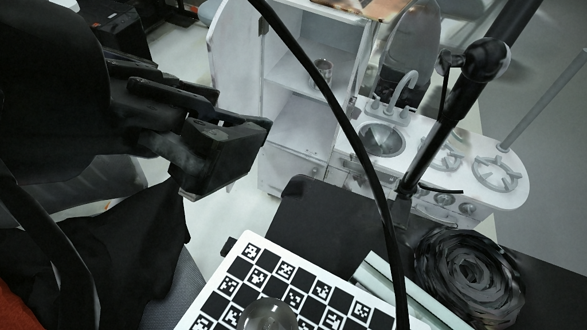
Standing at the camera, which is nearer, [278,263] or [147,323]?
[278,263]

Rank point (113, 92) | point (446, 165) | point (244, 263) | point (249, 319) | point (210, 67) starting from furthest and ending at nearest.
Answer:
point (446, 165) > point (210, 67) > point (244, 263) > point (249, 319) > point (113, 92)

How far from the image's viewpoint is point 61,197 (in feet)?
1.885

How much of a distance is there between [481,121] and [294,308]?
76.85 inches

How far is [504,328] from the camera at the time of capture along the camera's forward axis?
0.334 metres

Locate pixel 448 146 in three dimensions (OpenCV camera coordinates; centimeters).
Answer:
(49.8, -5.8, 97.5)

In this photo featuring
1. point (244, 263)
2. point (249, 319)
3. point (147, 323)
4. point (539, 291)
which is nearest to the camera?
point (249, 319)

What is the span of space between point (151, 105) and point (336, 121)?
3.402 ft

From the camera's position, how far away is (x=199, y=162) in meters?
0.129

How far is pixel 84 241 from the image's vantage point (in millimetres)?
542

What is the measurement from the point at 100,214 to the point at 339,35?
0.833 meters

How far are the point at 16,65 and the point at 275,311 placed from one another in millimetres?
259

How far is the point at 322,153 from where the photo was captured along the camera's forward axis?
1.031 metres

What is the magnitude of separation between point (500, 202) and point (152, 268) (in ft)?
2.953

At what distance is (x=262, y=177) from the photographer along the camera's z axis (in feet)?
3.932

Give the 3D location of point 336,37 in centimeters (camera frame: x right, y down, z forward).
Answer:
(13.9, -41.5, 98.8)

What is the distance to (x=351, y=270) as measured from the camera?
14.64 inches

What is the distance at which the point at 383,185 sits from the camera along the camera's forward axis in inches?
38.42

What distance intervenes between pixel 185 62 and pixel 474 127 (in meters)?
1.807

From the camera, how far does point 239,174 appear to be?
0.170 m

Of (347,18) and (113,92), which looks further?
(347,18)

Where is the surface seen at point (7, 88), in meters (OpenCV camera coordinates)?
(-0.084, -0.022, 0.089)

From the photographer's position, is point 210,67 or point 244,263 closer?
point 244,263
